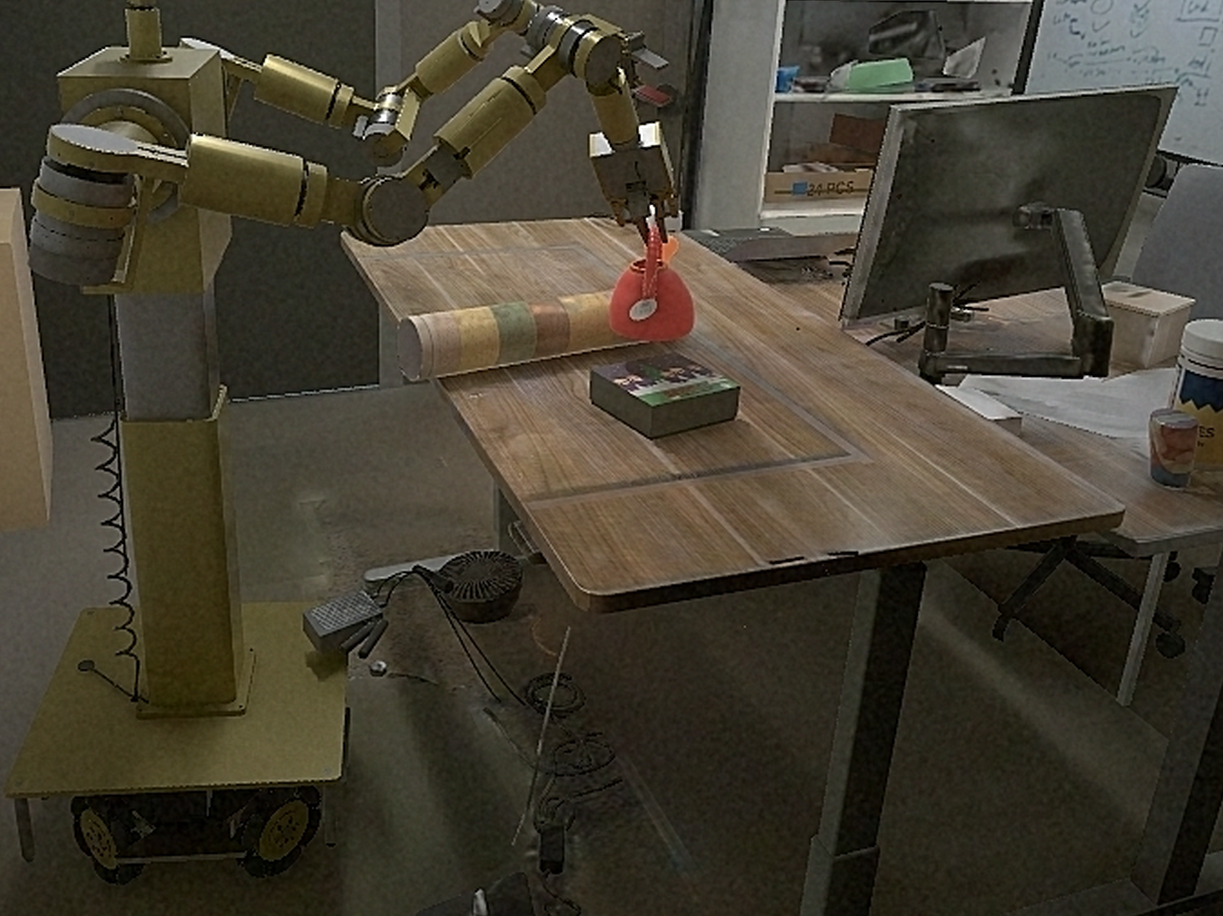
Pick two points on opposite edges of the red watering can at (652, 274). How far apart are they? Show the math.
Physical size ≈ 16.1 cm
Opposite edges: (652, 226), (652, 341)
Size in pixels = 341 - 226 = 115 px
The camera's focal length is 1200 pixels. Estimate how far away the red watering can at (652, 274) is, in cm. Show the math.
Depth = focal length × physical size / size in pixels = 1200 × 16.1 / 115 = 168.0 cm
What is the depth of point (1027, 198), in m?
2.112
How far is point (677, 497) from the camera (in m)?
1.479
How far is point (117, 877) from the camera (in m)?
1.938
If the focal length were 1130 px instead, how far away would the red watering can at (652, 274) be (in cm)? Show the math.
Depth = focal length × physical size / size in pixels = 1130 × 16.1 / 115 = 158.2 cm
